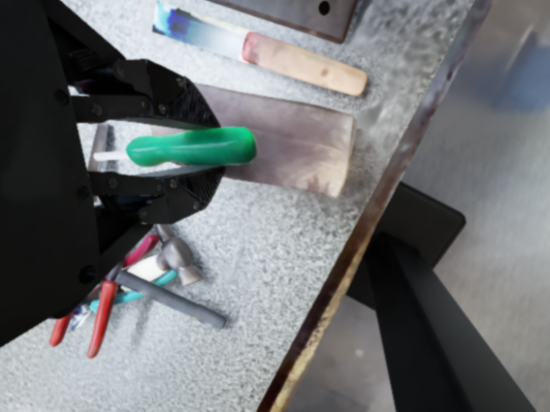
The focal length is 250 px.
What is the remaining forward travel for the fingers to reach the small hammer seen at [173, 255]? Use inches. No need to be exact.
Looks like 3 inches.
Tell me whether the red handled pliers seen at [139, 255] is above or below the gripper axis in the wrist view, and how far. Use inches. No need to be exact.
Looks like 5 inches down.
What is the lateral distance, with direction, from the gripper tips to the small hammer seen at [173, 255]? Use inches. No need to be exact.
Probably 3 inches left.
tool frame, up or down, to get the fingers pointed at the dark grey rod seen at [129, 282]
For pointing at the dark grey rod seen at [129, 282], the required vertical shift in the tool frame is down.
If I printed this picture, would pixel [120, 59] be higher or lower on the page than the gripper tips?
Pixel [120, 59] is higher in the picture.
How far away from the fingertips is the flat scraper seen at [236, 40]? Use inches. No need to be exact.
Around 6 inches to the flat scraper seen at [236, 40].
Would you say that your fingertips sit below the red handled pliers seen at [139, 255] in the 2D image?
No.
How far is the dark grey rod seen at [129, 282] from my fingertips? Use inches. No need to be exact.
Approximately 9 inches.
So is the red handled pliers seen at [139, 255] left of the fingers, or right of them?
I'd say left.
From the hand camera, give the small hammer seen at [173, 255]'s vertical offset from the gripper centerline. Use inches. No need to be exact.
The small hammer seen at [173, 255] is 5 inches down.
